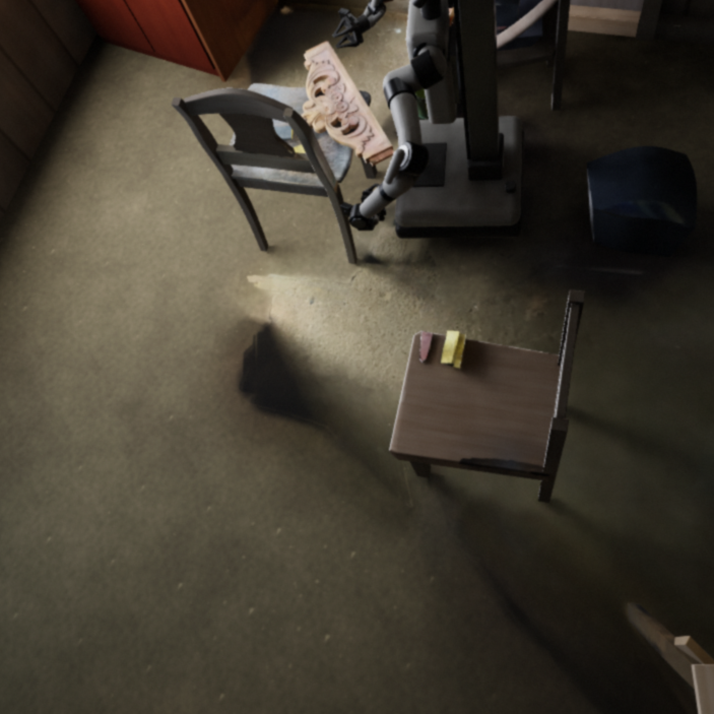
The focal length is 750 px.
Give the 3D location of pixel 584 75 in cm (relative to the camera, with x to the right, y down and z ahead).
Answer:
(96.2, -119.0, 316.5)

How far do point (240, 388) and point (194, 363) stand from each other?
236 mm

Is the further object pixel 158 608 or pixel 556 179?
pixel 556 179

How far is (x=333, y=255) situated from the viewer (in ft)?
10.130

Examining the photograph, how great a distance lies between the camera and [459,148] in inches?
114.63

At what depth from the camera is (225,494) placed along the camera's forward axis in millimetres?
2805

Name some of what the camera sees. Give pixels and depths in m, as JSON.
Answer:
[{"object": "dark blue container", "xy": [630, 200], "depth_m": 2.565}, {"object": "wooden chair", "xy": [435, 413], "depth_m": 2.286}, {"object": "carved wooden panel", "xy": [370, 140], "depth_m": 2.650}]

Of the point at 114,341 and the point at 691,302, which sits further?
the point at 114,341

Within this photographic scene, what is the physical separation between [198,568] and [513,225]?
1723mm

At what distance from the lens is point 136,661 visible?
264.5 centimetres

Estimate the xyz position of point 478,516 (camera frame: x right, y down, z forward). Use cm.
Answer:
(42.3, 55.3, 259.9)

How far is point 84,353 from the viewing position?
314.8 centimetres

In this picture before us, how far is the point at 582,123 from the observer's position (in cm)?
307.9

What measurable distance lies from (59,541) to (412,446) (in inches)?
58.94

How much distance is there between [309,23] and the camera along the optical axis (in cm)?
356.8

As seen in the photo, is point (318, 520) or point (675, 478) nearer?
point (675, 478)

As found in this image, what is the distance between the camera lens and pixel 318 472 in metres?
2.766

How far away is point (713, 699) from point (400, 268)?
1.807 meters
